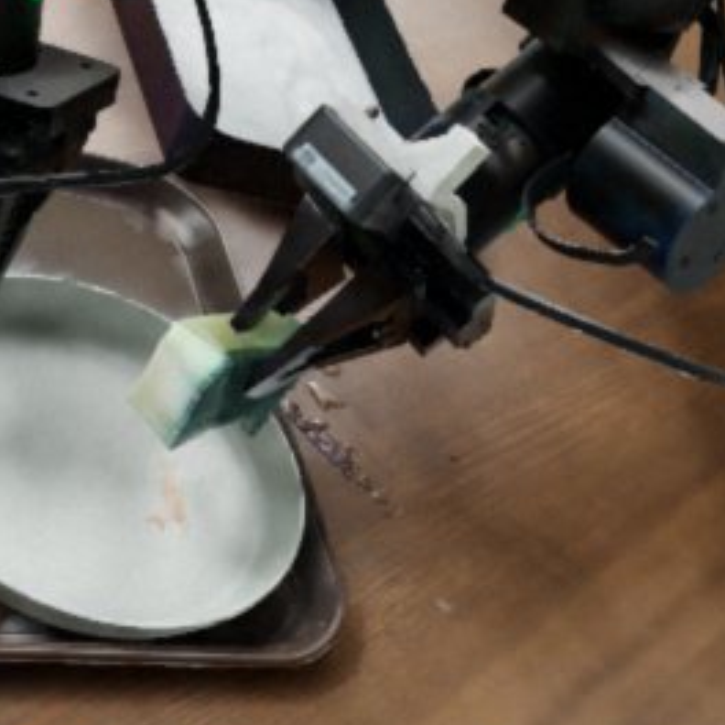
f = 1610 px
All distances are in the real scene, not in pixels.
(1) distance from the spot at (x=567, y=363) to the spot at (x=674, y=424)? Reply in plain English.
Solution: I'd say 3.1 inches.
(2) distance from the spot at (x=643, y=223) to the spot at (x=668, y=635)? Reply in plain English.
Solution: I'd say 10.6 inches.
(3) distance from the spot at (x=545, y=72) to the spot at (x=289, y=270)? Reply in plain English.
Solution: I'd say 5.4 inches.
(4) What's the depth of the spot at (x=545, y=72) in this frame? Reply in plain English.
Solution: The depth is 26.7 inches.
